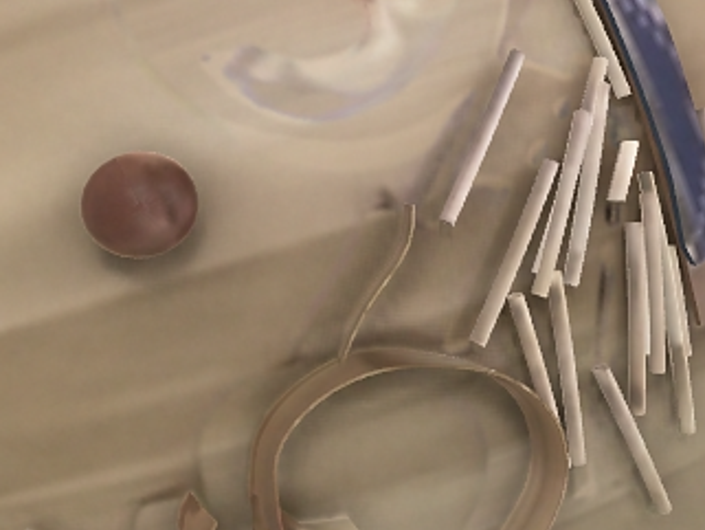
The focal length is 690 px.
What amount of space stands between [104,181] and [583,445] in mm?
132

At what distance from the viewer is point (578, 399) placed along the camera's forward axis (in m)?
0.167

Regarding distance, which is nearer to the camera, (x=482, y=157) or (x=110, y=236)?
(x=110, y=236)

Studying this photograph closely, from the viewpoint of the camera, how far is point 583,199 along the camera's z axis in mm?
165

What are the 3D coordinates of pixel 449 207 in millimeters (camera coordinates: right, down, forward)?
(23, -13, 159)

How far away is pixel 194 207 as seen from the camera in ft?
0.476

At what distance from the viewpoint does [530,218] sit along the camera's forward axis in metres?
0.162

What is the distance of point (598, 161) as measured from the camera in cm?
16.4

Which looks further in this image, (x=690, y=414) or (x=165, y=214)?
(x=690, y=414)

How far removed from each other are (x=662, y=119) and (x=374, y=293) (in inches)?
3.48

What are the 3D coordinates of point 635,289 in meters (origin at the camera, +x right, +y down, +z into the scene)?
(0.073, 0.006, 0.168)

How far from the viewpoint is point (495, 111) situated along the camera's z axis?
15.9 cm

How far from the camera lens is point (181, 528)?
0.519ft

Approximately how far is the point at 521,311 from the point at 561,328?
1.2cm

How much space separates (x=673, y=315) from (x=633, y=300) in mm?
13

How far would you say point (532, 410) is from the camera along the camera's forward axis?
163 millimetres
